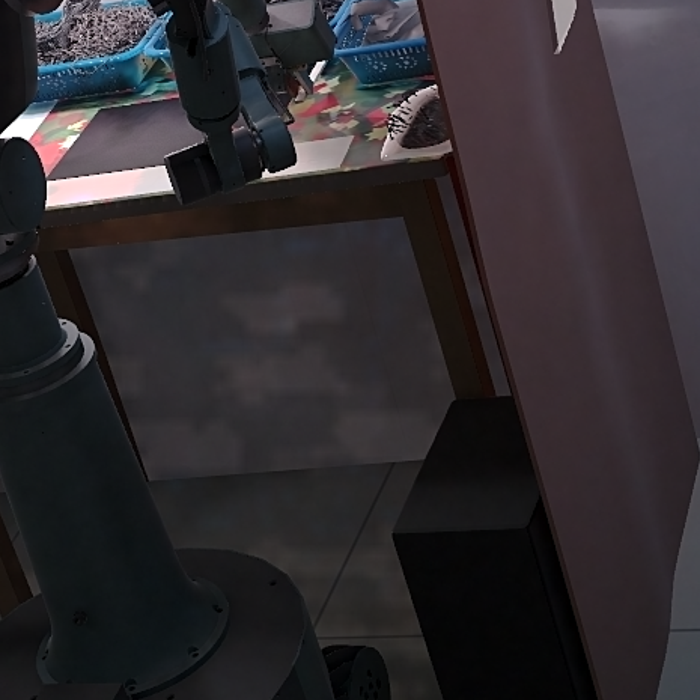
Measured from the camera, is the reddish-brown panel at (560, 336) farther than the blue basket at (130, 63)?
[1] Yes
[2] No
2
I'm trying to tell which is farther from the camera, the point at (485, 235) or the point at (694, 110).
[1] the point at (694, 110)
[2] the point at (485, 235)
1
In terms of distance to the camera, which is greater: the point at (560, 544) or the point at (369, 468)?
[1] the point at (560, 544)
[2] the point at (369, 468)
2
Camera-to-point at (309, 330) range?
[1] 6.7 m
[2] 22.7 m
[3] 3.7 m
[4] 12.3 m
3
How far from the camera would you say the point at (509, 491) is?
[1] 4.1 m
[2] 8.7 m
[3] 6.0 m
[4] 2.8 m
4
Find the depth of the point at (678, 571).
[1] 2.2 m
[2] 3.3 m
2
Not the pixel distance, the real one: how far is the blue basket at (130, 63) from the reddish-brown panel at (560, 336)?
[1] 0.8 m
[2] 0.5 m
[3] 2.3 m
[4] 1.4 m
1
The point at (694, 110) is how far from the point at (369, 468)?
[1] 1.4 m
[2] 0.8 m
2
